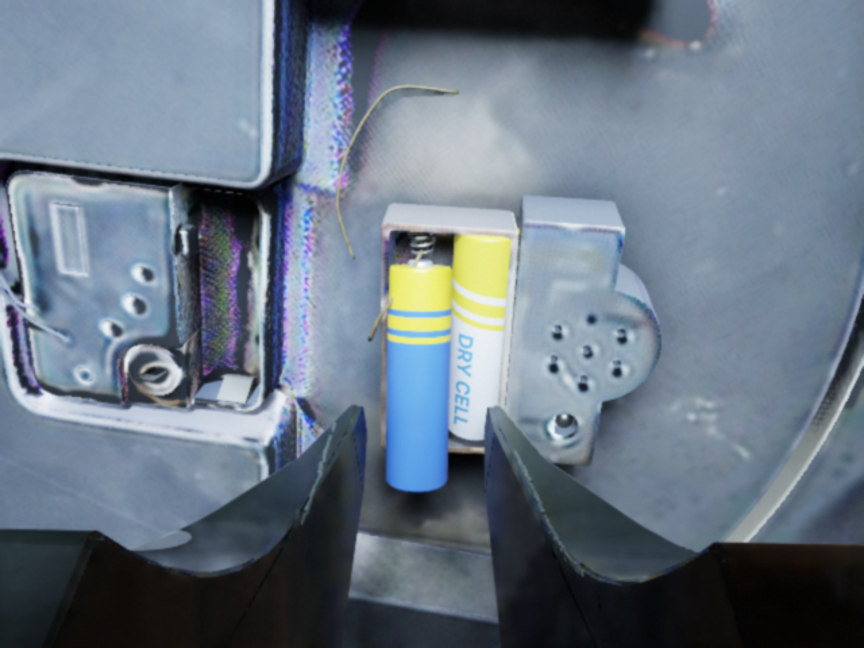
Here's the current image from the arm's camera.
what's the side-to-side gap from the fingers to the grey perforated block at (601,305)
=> Right: 3.7 centimeters
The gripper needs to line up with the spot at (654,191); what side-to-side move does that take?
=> Right: 4.9 centimeters
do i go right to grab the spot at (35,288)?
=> No
